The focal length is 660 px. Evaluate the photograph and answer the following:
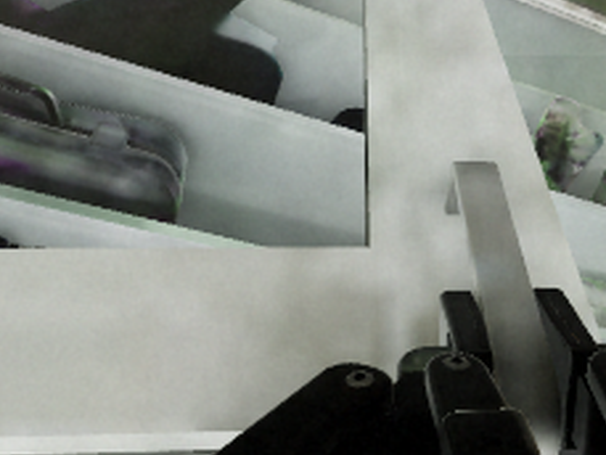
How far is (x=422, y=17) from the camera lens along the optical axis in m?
0.328

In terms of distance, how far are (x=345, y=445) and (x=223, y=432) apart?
0.172 feet

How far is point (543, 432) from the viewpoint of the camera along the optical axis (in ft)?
0.427

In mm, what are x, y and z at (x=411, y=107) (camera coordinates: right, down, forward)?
(45, -49, 264)

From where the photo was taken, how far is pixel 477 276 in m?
0.158

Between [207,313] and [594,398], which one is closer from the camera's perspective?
[594,398]

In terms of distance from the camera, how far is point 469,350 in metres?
0.132

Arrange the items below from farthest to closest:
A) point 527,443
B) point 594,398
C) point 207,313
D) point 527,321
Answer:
point 207,313 → point 527,321 → point 594,398 → point 527,443

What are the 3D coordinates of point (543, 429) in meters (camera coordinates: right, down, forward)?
(0.050, 0.042, 0.130)

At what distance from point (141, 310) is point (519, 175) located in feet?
0.438

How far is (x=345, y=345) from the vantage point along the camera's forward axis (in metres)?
0.177

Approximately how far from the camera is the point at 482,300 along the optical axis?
152 millimetres

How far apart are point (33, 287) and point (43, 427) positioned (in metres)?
0.048

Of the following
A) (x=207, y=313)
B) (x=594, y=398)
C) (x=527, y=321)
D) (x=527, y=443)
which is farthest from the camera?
(x=207, y=313)

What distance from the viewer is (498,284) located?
0.155 meters

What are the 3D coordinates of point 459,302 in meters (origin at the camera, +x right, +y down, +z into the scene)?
(0.038, 0.018, 0.154)

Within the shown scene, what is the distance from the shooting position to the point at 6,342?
0.609 ft

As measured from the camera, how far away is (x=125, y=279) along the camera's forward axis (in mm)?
200

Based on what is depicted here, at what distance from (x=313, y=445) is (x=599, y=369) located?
5.5 cm

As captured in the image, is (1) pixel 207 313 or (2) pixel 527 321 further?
(1) pixel 207 313

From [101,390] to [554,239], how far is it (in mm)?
137

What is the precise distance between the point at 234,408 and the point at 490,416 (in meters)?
0.083

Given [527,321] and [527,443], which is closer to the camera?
[527,443]
